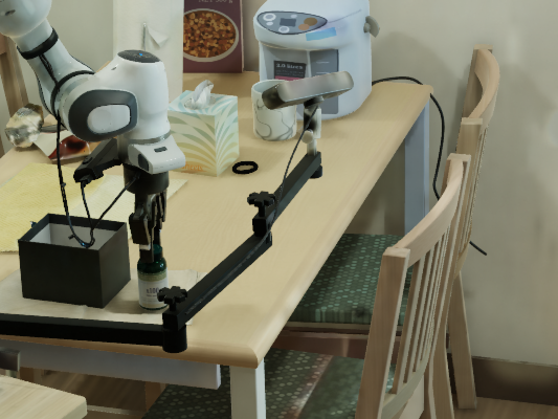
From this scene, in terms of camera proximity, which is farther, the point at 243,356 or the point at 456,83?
the point at 456,83

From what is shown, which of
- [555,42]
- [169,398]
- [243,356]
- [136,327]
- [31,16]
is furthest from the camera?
[555,42]

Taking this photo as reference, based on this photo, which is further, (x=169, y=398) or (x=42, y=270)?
(x=169, y=398)

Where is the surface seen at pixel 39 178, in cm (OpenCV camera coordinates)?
(-46.7, -6.0, 398.0)

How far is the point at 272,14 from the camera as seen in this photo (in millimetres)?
4167

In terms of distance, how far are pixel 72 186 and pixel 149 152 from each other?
70.1cm

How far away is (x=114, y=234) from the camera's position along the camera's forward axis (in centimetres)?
346.5

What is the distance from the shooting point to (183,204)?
3868mm

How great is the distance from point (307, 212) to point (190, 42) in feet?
2.721

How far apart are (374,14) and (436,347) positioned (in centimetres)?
77.9

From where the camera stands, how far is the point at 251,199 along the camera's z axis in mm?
2756

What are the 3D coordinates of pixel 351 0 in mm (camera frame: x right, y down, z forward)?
(150, -435, 4254)

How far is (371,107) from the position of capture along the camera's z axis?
4.323 metres

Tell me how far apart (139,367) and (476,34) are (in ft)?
4.403

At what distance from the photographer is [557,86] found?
14.448 feet

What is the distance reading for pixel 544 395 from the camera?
15.408ft

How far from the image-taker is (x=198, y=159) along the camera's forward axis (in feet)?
13.088
